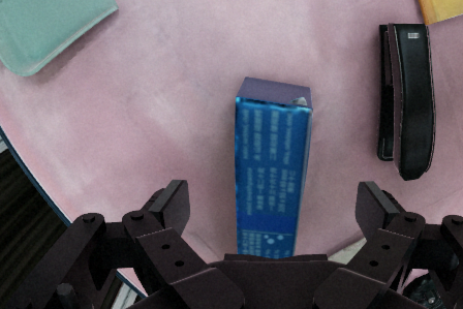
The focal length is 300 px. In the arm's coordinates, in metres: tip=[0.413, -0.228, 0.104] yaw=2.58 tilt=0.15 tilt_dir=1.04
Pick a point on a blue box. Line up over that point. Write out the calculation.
Blue box: at (273, 130)
Going straight down, the gripper lands at: (272, 146)
Error right in the image ~ 0.001 m
Error up in the image ~ 0.012 m
Image right, in the arm's axes = (cos(yaw), sin(yaw)) = (cos(2.58), sin(2.58)) = (-0.846, 0.533)
Image up, in the arm's axes = (-sin(yaw), cos(yaw)) = (-0.533, -0.846)
Move = error right * image right + error up * image up = 0.001 * (-0.846, 0.533) + 0.012 * (-0.533, -0.846) = (-0.007, -0.010) m
Goal = tip + move = (0.413, -0.228) + (-0.007, -0.010) = (0.406, -0.238) m
Length of the move = sqrt((-0.007)**2 + (-0.010)**2) = 0.012 m
Lined up already (within 0.02 m)? 0.012 < 0.02, so yes
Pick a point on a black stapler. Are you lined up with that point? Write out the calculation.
Black stapler: at (401, 45)
Going straight down, the gripper lands at: (272, 146)
Error right in the image ~ 0.090 m
Error up in the image ~ 0.072 m
Image right, in the arm's axes = (cos(yaw), sin(yaw)) = (cos(2.58), sin(2.58)) = (-0.846, 0.533)
Image up, in the arm's axes = (-sin(yaw), cos(yaw)) = (-0.533, -0.846)
Move = error right * image right + error up * image up = 0.090 * (-0.846, 0.533) + 0.072 * (-0.533, -0.846) = (-0.115, -0.013) m
Goal = tip + move = (0.413, -0.228) + (-0.115, -0.013) = (0.298, -0.241) m
Length of the move = sqrt((-0.115)**2 + (-0.013)**2) = 0.116 m
Lined up (within 0.02 m)? 0.116 >= 0.02, so no
